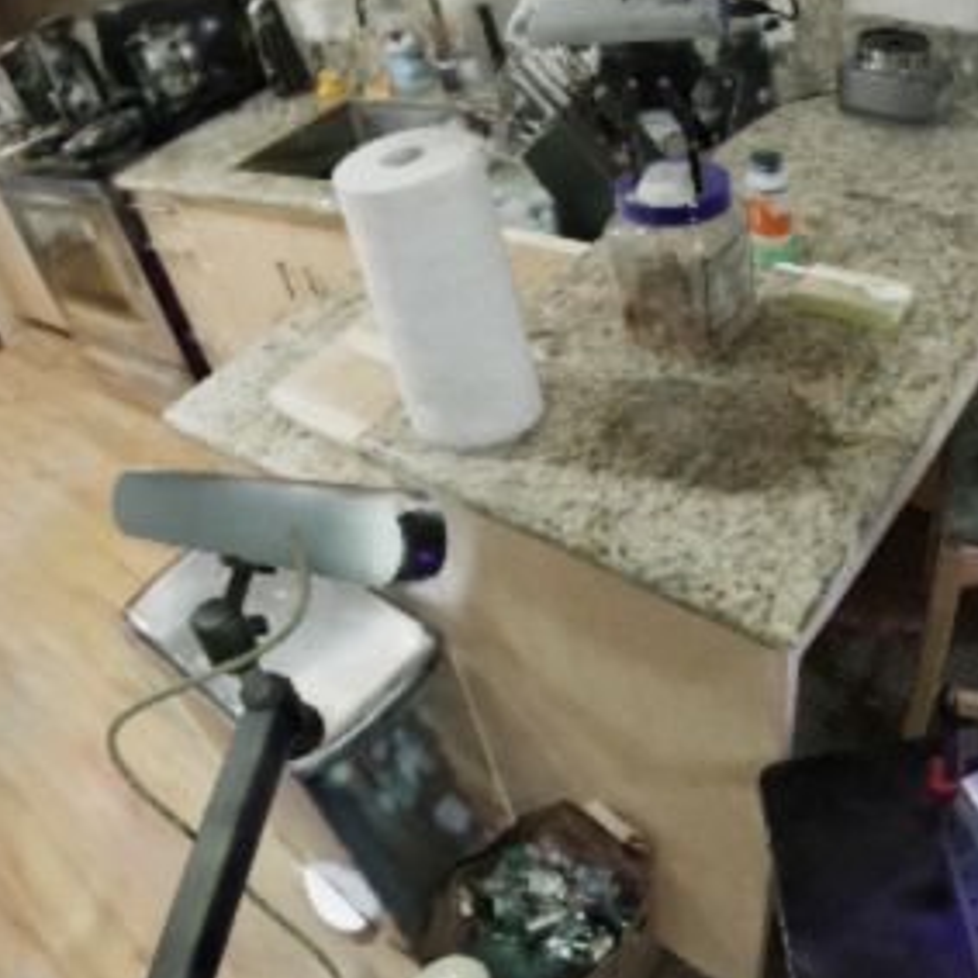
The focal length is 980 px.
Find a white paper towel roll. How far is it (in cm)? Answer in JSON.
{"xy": [412, 181], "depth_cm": 73.2}
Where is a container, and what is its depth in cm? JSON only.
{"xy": [699, 267], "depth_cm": 84.5}
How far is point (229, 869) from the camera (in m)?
0.416
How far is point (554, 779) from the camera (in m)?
1.339
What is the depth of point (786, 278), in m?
0.997
